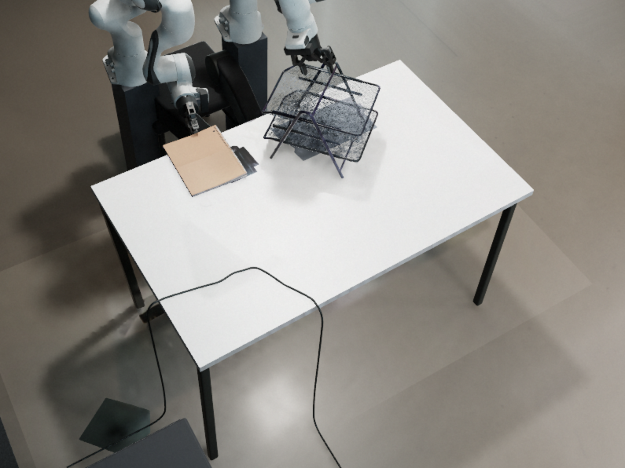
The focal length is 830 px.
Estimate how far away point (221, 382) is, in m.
3.12
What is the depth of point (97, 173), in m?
3.77
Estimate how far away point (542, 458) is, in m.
2.99
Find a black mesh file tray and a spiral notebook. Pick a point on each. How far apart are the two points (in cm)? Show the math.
Black mesh file tray: at (288, 129), depth ≈ 275.5 cm
Spiral notebook: at (193, 163), depth ≈ 284.4 cm
Offset across the image ≈ 34.9 cm
Depth offset = 284.4 - 275.5 = 8.9 cm
Total distance = sqrt(offset across the image^2 + depth offset^2) = sqrt(34.9^2 + 8.9^2) = 36.0 cm
